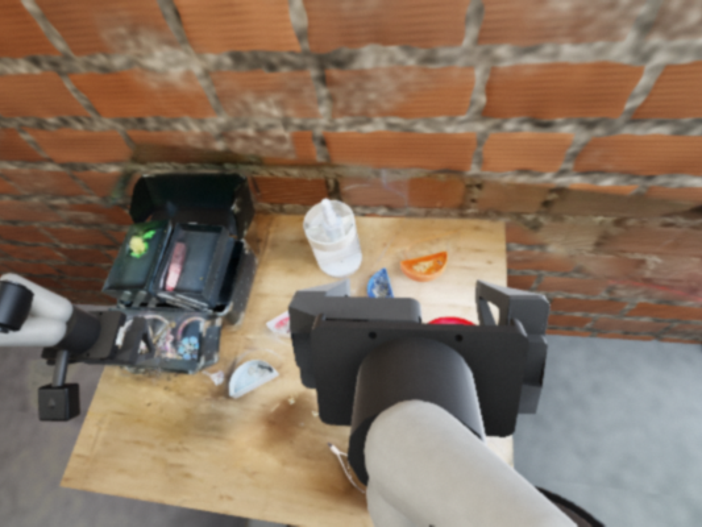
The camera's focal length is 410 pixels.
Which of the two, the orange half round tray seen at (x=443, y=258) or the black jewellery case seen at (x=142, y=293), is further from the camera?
the orange half round tray

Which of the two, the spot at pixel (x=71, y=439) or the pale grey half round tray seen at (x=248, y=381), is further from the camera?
the spot at pixel (x=71, y=439)

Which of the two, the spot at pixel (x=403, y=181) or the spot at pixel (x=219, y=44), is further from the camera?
the spot at pixel (x=403, y=181)

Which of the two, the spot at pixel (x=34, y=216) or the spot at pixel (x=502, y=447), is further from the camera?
the spot at pixel (x=34, y=216)

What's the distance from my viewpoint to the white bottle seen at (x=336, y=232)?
76.7 centimeters

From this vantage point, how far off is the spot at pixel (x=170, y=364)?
74.5 centimeters

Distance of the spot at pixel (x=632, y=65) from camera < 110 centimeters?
yes

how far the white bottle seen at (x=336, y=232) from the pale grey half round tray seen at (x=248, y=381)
34.9 centimeters

